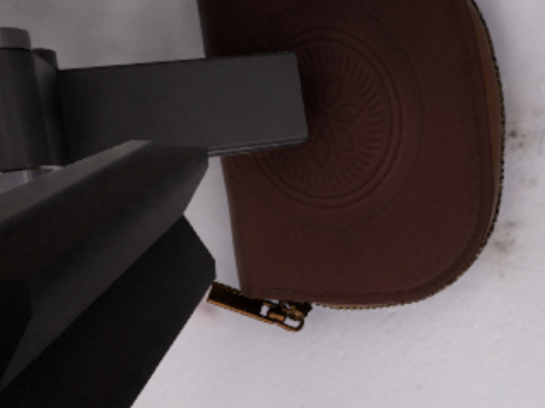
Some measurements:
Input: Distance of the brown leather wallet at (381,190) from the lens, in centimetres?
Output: Roughly 18.9 cm from the viewpoint.
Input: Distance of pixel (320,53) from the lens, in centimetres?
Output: Roughly 19.3 cm from the viewpoint.
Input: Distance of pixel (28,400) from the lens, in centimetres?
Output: Roughly 6.4 cm from the viewpoint.
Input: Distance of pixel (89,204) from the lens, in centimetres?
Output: Roughly 7.7 cm from the viewpoint.
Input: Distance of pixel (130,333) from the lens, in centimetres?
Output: Roughly 8.2 cm from the viewpoint.
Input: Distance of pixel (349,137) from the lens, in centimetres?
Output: Roughly 19.2 cm from the viewpoint.
